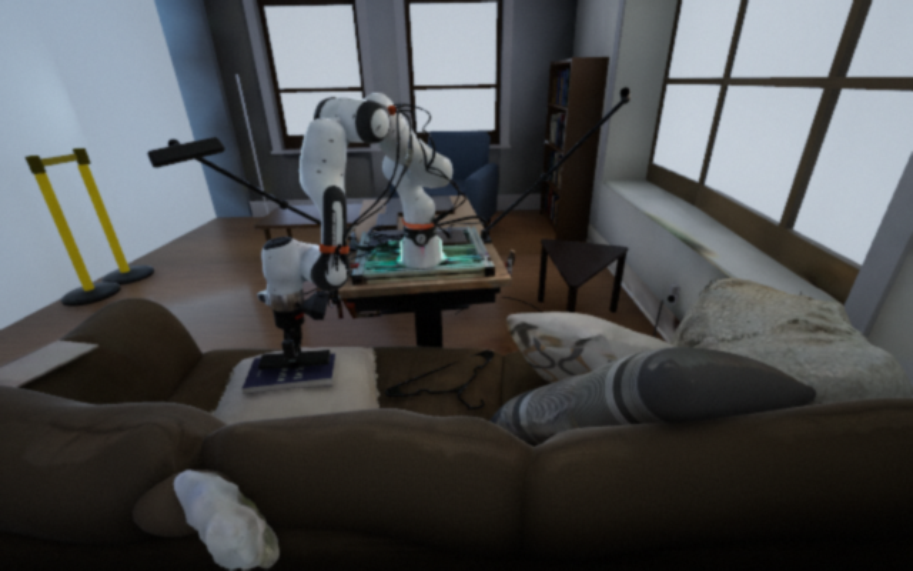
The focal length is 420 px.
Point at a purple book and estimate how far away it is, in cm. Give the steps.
Position in the image: (281, 381)
Endpoints: (247, 376), (333, 368)
Size in the image = √((333 - 247)² + (376 - 368)²) = 86 px
Actual size ≈ 22.7 cm
Depth = focal length × actual size / size in the image = 420 × 22.7 / 86 = 110.9 cm
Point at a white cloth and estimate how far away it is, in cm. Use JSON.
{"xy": [234, 544], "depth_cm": 50.9}
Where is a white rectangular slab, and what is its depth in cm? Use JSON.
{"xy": [62, 353], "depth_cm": 106.0}
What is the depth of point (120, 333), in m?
1.235
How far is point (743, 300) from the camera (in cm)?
117.8
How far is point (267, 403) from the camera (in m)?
1.079
